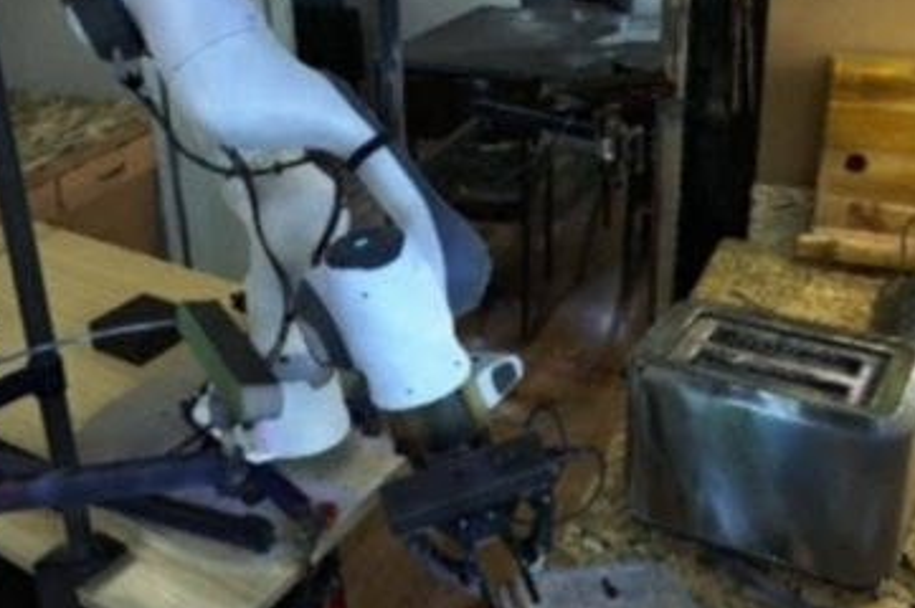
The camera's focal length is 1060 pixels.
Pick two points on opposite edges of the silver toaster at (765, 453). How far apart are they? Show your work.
True size ≈ 25.0 cm
Endpoints: (744, 559), (794, 316)
Apparent size = √((794 − 744)² + (559 − 316)²) = 248 px
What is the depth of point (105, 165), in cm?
268.9
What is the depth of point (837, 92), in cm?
158.0
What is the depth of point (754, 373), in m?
1.061
